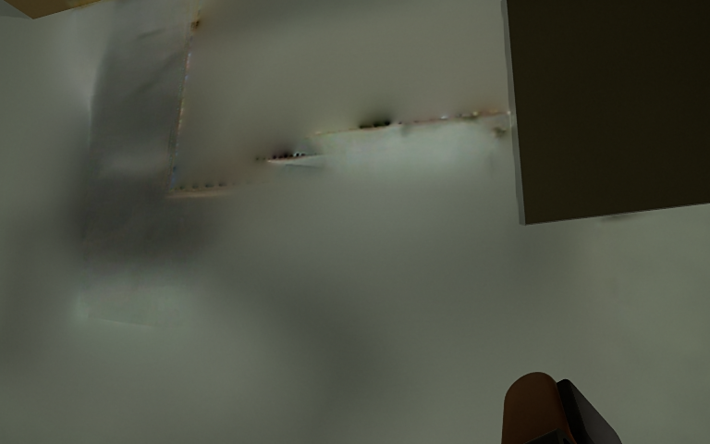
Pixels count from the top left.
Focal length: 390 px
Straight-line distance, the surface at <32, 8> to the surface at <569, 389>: 1.95 m.
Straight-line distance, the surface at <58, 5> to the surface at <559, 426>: 1.88 m.
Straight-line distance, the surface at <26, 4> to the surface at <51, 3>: 0.10 m.
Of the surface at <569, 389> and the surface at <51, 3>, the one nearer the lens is the surface at <569, 389>.
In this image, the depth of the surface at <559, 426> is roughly 0.09 m.
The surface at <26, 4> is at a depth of 1.38 m.
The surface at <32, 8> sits 1.40 m from the camera.
